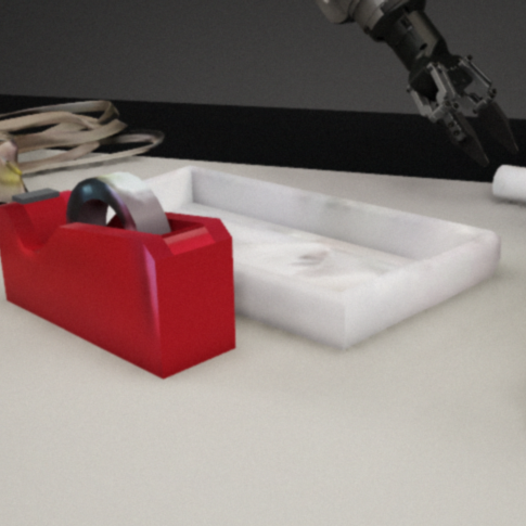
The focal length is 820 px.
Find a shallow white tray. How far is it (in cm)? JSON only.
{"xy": [311, 254], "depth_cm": 69.9}
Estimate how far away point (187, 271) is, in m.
0.486
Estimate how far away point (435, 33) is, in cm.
85.0
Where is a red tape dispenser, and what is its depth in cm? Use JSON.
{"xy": [76, 272], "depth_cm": 53.1}
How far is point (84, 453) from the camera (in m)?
0.420
